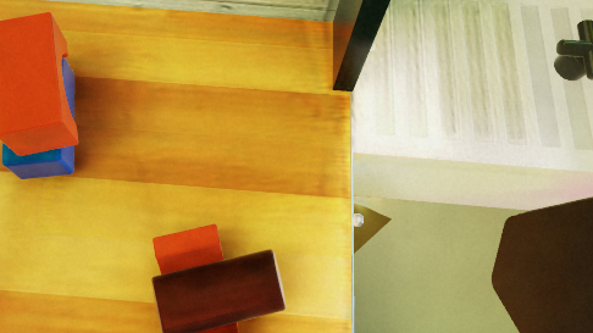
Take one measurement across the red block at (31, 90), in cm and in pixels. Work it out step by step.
Physical size ≈ 6.6 cm
Opposite edges: (23, 17), (38, 152)
Size in the image = √((38 − 23)² + (152 − 17)²) = 136 px
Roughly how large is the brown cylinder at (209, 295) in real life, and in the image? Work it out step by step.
Physical size ≈ 5.4 cm
Opposite edges: (156, 308), (280, 279)
Size in the image = √((280 − 156)² + (308 − 279)²) = 127 px
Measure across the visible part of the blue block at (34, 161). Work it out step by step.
Physical size ≈ 3.7 cm
Opposite edges: (1, 160), (74, 163)
Size in the image = √((74 − 1)² + (163 − 160)²) = 73 px
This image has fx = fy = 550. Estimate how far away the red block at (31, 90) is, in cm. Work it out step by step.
Depth = focal length × physical size ÷ size in the image = 550 × 6.6 ÷ 136 = 26.7 cm
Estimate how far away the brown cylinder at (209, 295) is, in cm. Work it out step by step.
Depth = focal length × physical size ÷ size in the image = 550 × 5.4 ÷ 127 = 23.4 cm
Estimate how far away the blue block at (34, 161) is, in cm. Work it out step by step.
Depth = focal length × physical size ÷ size in the image = 550 × 3.7 ÷ 73 = 27.9 cm
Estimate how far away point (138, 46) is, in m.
0.328
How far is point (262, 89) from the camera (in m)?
0.317
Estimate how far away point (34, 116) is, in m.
0.246
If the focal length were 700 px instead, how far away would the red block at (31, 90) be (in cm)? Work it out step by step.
Depth = focal length × physical size ÷ size in the image = 700 × 6.6 ÷ 136 = 34.0 cm
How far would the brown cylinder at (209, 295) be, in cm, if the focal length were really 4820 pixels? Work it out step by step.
Depth = focal length × physical size ÷ size in the image = 4820 × 5.4 ÷ 127 = 204.9 cm
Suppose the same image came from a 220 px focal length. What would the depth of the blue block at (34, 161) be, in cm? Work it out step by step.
Depth = focal length × physical size ÷ size in the image = 220 × 3.7 ÷ 73 = 11.2 cm
